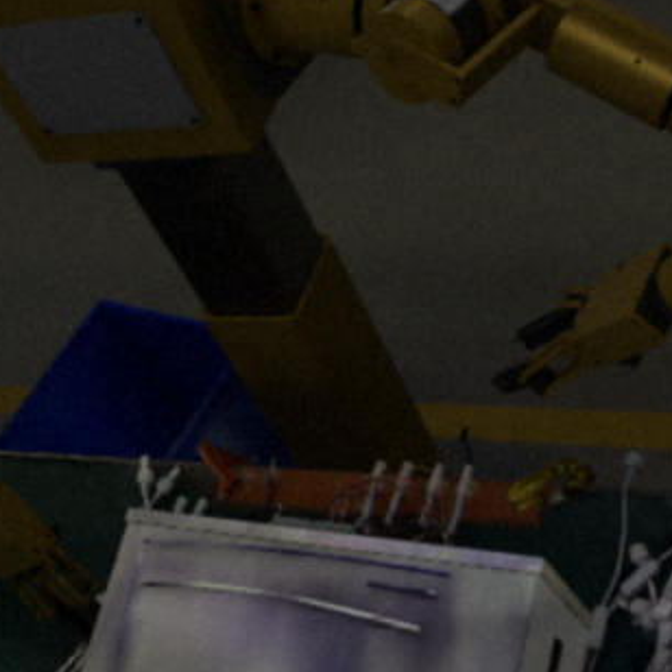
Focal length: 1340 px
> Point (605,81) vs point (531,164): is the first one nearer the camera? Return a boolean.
true
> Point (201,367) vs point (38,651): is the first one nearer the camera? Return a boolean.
false
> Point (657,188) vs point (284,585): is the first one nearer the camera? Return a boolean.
false
